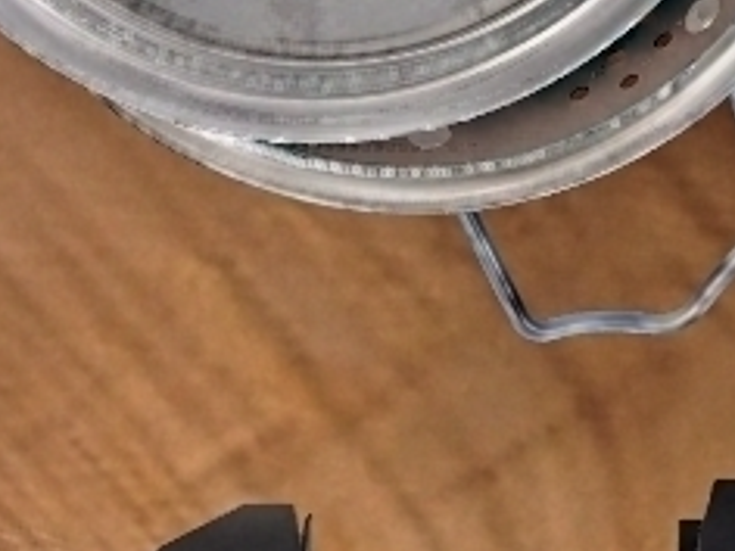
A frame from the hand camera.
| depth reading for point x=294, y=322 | 25.4 centimeters |
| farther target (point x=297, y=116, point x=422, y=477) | Point x=422, y=477 |
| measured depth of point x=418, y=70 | 20.1 centimeters |
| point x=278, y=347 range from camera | 25.6 centimeters |
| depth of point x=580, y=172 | 20.5 centimeters |
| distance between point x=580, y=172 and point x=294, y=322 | 6.3 centimeters |
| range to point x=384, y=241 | 25.0 centimeters |
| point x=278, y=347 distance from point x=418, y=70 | 6.6 centimeters |
